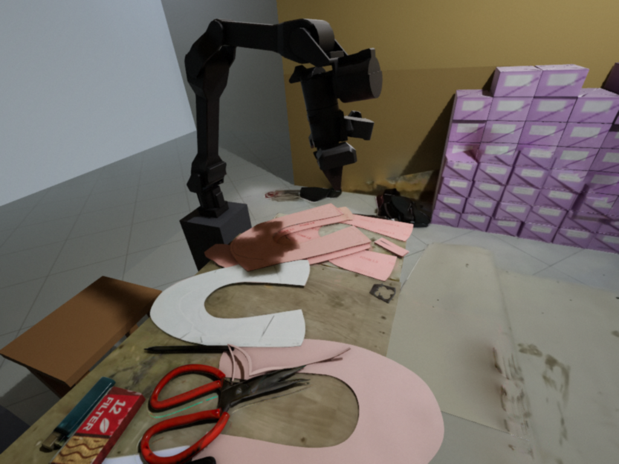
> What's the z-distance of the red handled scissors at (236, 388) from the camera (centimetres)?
37.1 cm.
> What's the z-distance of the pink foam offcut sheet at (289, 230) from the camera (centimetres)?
70.3 cm.
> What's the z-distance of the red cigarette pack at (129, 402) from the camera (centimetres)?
35.7 cm.
